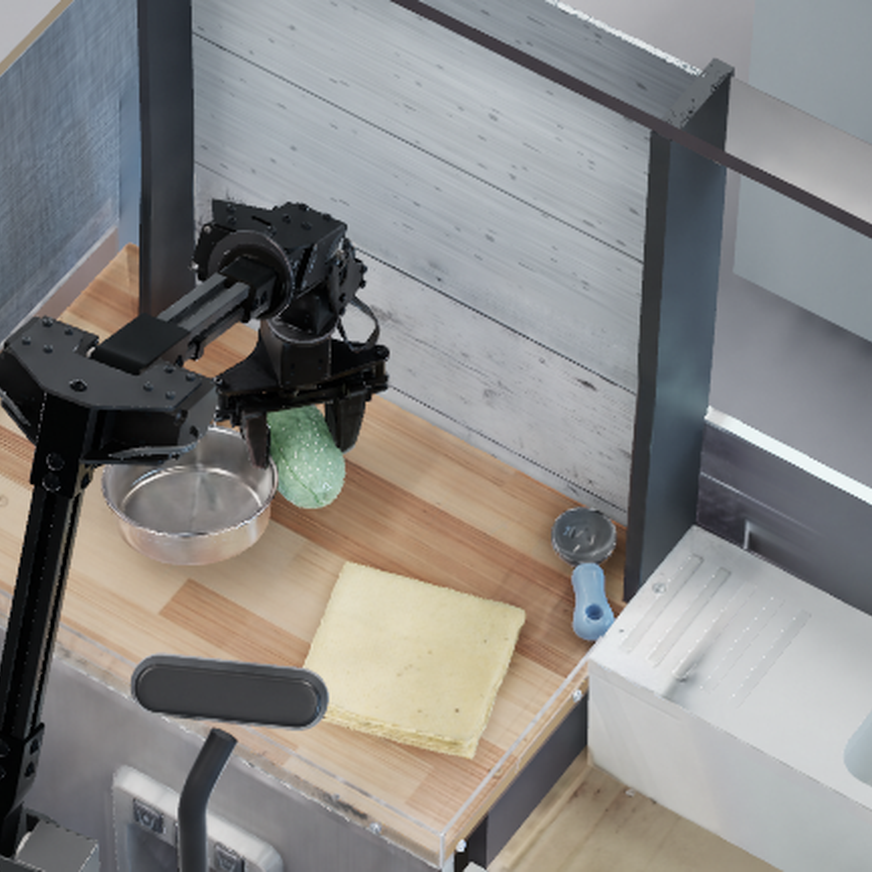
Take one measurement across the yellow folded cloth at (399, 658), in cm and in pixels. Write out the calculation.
Real size ~ 10.7 cm
Edges: (315, 635), (500, 686)
Size in the image = sqrt((500 - 315)**2 + (686 - 635)**2) = 192 px
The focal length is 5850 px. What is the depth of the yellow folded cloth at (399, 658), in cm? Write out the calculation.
Depth = focal length * real size / size in the image = 5850 * 10.7 / 192 = 326.0 cm
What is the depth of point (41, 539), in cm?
288.6
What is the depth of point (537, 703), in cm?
318.9
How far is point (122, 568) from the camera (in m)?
3.253
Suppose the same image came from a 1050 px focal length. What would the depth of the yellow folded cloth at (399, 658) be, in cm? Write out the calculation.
Depth = focal length * real size / size in the image = 1050 * 10.7 / 192 = 58.5 cm
